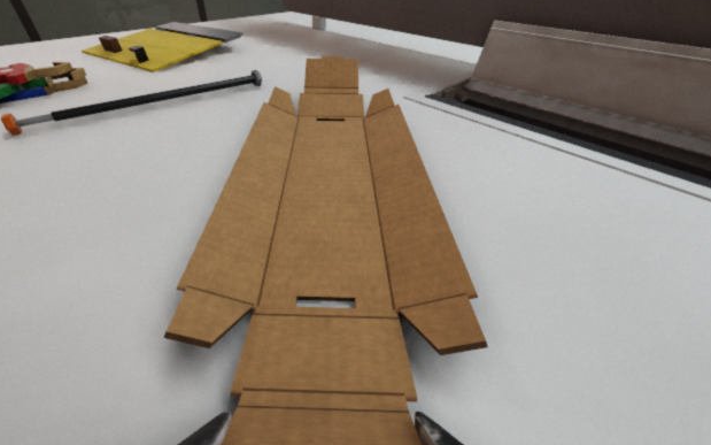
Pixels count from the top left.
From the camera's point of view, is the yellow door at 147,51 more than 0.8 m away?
Nope.
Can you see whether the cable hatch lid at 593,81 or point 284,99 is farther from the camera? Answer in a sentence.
The cable hatch lid at 593,81, it's more distant.
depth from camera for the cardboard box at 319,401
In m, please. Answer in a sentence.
The camera is 0.087 m from the cardboard box at 319,401.
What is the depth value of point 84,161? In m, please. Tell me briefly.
Approximately 0.184 m.
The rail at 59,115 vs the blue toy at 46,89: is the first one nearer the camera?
Yep.
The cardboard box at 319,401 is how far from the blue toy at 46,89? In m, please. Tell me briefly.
Just about 0.367 m.
